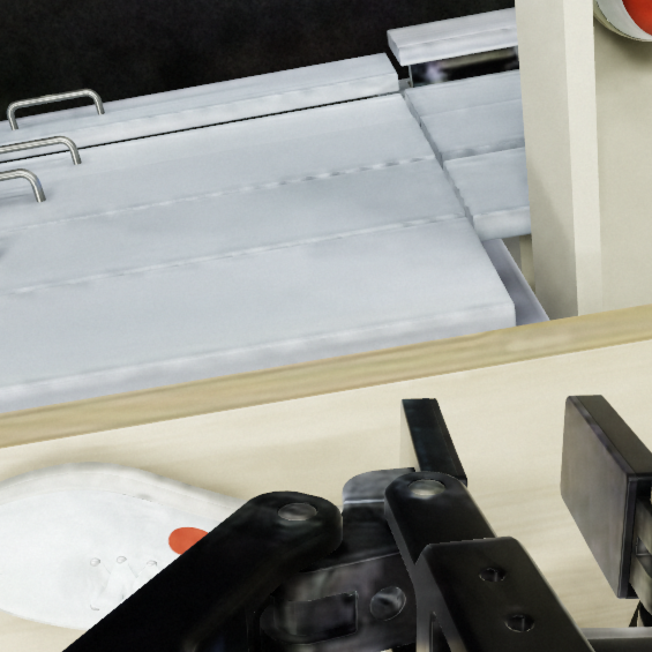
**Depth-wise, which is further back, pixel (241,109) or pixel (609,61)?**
pixel (241,109)

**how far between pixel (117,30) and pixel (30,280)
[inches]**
26.8 inches

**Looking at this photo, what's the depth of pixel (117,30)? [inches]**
46.2 inches

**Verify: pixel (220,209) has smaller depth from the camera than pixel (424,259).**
no

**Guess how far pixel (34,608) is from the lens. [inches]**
15.8 inches

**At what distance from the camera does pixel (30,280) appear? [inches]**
23.4 inches

